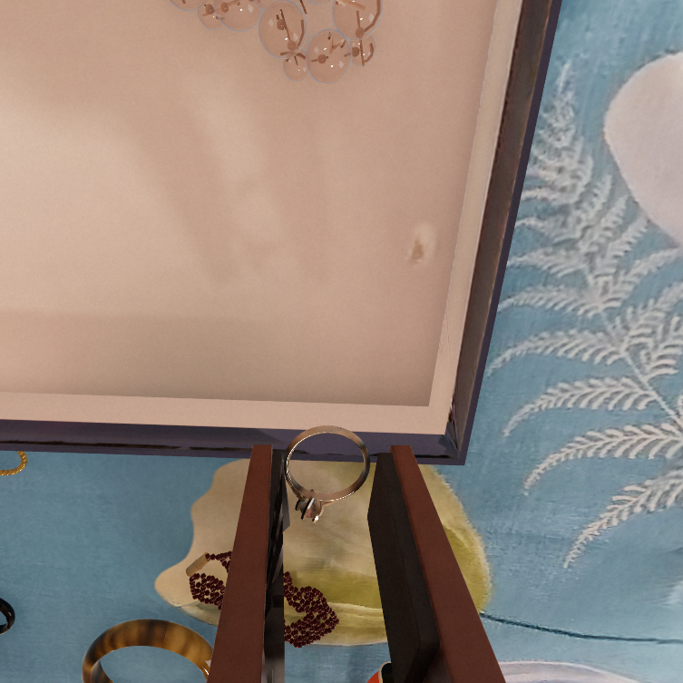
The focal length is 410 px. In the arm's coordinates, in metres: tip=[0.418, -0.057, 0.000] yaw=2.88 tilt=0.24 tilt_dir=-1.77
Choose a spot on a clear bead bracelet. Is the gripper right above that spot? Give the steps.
Clear bead bracelet: pixel (363, 2)
Spot straight below the gripper: (318, 384)
Gap right in the picture ≈ 0.007 m
Gap up in the picture ≈ 0.106 m
Picture right, in the arm's axes = (cos(yaw), sin(yaw)) = (cos(2.88), sin(2.88)) = (-0.966, 0.259)
Picture up, in the arm's axes = (-sin(yaw), cos(yaw)) = (-0.259, -0.966)
Move = gap right · picture right + gap up · picture up = 0.007 · (-0.966, 0.259) + 0.106 · (-0.259, -0.966) = (-0.034, -0.101) m
Goal = tip + move = (0.418, -0.057) + (-0.034, -0.101) = (0.384, -0.158) m
Length of the move = √((-0.034)² + (-0.101)²) = 0.107 m
Lined up (within 0.02 m)? 0.107 ≥ 0.02, so no
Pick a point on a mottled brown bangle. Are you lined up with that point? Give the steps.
Mottled brown bangle: pixel (144, 628)
Spot straight below the gripper: (318, 384)
Gap right in the picture ≈ -0.072 m
Gap up in the picture ≈ -0.117 m
Picture right, in the arm's axes = (cos(yaw), sin(yaw)) = (cos(2.88), sin(2.88)) = (-0.966, 0.259)
Picture up, in the arm's axes = (-sin(yaw), cos(yaw)) = (-0.259, -0.966)
Move = gap right · picture right + gap up · picture up = -0.072 · (-0.966, 0.259) + (-0.117) · (-0.259, -0.966) = (0.100, 0.094) m
Goal = tip + move = (0.418, -0.057) + (0.100, 0.094) = (0.518, 0.037) m
Length of the move = √(0.100² + 0.094²) = 0.137 m
Lined up (within 0.02 m)? 0.137 ≥ 0.02, so no
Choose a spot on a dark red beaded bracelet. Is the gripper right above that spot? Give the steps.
Dark red beaded bracelet: pixel (321, 629)
Spot straight below the gripper: (318, 384)
Gap right in the picture ≈ 0.005 m
Gap up in the picture ≈ -0.122 m
Picture right, in the arm's axes = (cos(yaw), sin(yaw)) = (cos(2.88), sin(2.88)) = (-0.966, 0.259)
Picture up, in the arm's axes = (-sin(yaw), cos(yaw)) = (-0.259, -0.966)
Move = gap right · picture right + gap up · picture up = 0.005 · (-0.966, 0.259) + (-0.122) · (-0.259, -0.966) = (0.027, 0.119) m
Goal = tip + move = (0.418, -0.057) + (0.027, 0.119) = (0.445, 0.062) m
Length of the move = √(0.027² + 0.119²) = 0.122 m
Lined up (within 0.02 m)? 0.122 ≥ 0.02, so no
